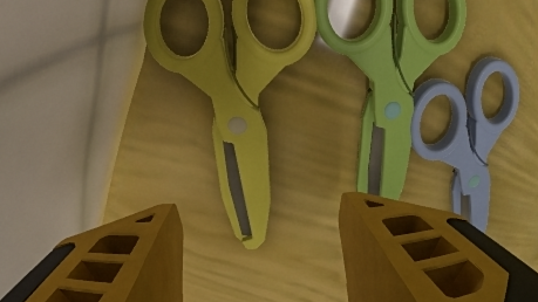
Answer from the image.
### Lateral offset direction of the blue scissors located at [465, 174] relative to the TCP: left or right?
right

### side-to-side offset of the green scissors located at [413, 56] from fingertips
6.1 cm right

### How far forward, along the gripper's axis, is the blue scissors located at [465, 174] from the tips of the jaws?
2.9 cm

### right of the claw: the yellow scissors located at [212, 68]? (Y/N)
N

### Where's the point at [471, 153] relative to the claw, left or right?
right

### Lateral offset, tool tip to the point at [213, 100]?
1.6 cm left

